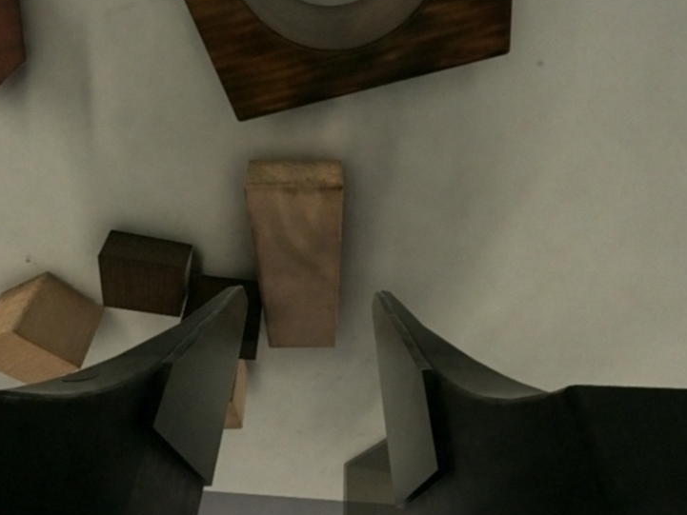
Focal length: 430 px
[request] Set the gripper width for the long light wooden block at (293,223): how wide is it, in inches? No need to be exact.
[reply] I'd say 1 inch.
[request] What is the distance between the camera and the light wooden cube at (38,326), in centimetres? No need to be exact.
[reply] Estimated at 16 centimetres.
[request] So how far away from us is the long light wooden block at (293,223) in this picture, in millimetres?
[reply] It's 141 millimetres away.
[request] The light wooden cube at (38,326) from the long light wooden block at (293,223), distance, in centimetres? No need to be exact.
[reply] Estimated: 11 centimetres.
